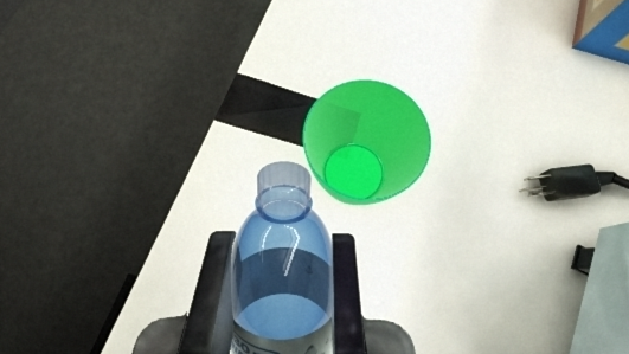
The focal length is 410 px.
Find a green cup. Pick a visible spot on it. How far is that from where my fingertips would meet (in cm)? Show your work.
Where the fingertips would meet: pixel (283, 250), depth: about 12.8 cm
Green cup: pixel (373, 155), depth: about 32.6 cm
Forward = object depth - fingertip depth = 32.6 - 12.8 = 19.8 cm
Right of the fingertips: about 5.5 cm
Down from the fingertips: about -3.3 cm
Straight-line distance = sqrt(forward^2 + right^2 + down^2) = sqrt(19.8^2 + 5.5^2 + (-3.3)^2) = 20.8 cm
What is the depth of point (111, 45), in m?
1.236
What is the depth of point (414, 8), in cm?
37.0
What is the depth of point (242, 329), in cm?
11.8
